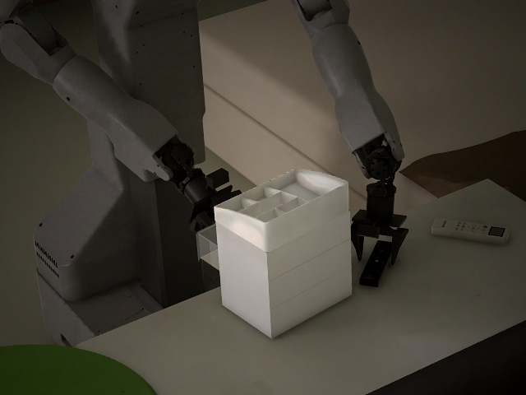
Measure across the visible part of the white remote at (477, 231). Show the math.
Real size: about 16.6 cm
Edges: (432, 225), (508, 236)
Size in pixels = sqrt((508 - 432)^2 + (236 - 225)^2) = 77 px
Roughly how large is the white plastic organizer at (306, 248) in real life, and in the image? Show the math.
Real size: about 30.1 cm
Edges: (220, 285), (349, 213)
Size in pixels = sqrt((349 - 220)^2 + (285 - 213)^2) = 148 px
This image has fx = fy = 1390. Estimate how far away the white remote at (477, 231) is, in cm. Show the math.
Distance = focal length * real size / size in pixels = 1390 * 16.6 / 77 = 299.7 cm
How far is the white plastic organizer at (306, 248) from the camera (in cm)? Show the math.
Distance = focal length * real size / size in pixels = 1390 * 30.1 / 148 = 282.7 cm
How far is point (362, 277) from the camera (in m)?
2.873
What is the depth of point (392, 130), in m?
2.872
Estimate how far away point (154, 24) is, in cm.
300.9
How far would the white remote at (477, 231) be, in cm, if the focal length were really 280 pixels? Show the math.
Distance = focal length * real size / size in pixels = 280 * 16.6 / 77 = 60.4 cm
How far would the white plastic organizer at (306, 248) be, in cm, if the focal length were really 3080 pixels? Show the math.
Distance = focal length * real size / size in pixels = 3080 * 30.1 / 148 = 626.4 cm
